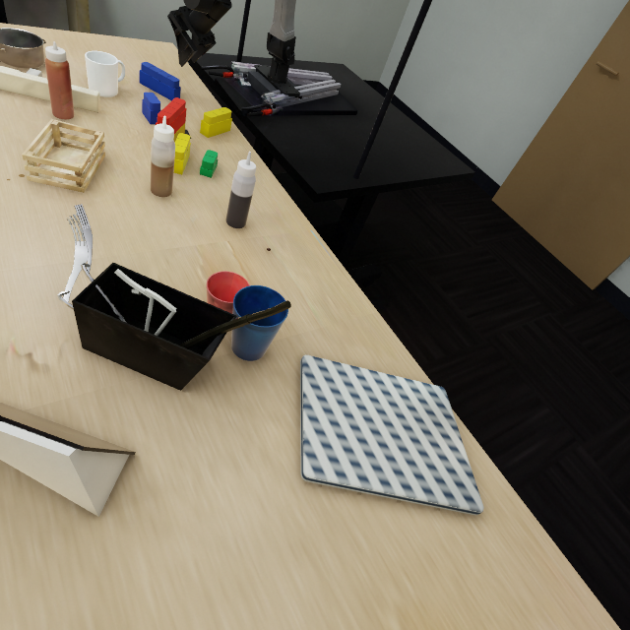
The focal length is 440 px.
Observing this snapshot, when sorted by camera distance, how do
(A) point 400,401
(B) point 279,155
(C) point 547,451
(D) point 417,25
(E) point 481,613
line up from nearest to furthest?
(E) point 481,613
(A) point 400,401
(D) point 417,25
(B) point 279,155
(C) point 547,451

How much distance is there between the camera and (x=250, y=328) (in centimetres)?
68.9

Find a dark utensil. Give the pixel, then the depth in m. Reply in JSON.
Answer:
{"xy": [261, 314], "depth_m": 0.598}

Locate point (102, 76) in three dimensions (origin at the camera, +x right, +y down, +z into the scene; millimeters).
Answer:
(-563, -634, 1161)

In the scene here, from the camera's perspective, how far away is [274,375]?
2.516ft

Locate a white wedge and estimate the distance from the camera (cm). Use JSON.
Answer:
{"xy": [75, 472], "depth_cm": 47.6}

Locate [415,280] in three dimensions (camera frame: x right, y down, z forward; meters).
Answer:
(0.537, -0.186, 2.327)

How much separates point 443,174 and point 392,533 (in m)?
1.247

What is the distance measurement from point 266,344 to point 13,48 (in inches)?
43.19

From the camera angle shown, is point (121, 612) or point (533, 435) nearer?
point (121, 612)

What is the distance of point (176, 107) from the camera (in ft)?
3.571

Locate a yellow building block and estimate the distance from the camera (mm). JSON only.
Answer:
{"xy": [222, 122], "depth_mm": 1236}

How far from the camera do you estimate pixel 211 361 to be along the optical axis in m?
0.748

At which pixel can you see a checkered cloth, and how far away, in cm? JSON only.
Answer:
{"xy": [374, 436], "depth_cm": 71.9}

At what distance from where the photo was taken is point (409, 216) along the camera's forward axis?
9.008 feet

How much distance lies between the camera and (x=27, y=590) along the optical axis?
485 mm

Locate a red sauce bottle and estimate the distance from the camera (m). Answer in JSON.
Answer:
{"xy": [57, 69], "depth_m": 0.995}

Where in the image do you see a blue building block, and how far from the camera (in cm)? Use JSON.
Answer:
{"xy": [156, 75], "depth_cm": 127.4}

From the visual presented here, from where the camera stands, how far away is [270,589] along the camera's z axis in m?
0.553

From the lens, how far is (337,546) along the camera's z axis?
0.610 metres

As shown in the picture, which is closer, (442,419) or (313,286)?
(442,419)

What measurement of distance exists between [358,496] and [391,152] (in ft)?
4.012

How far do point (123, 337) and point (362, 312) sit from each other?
0.488m
